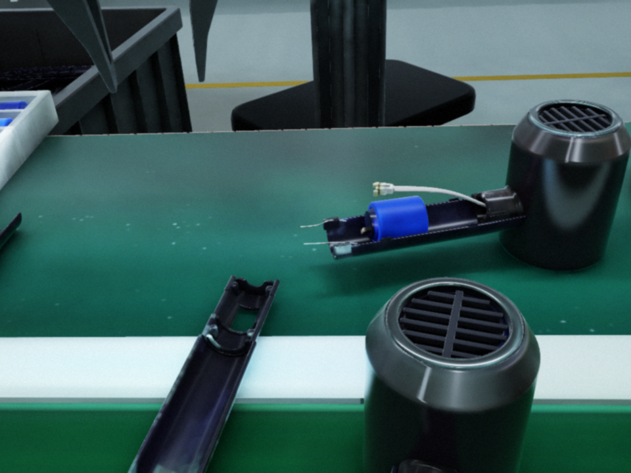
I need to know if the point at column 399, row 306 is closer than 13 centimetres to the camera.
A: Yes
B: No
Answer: B
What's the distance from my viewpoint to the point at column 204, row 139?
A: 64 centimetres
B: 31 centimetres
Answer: A
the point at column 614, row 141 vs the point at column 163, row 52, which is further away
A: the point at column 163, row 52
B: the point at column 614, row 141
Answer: A
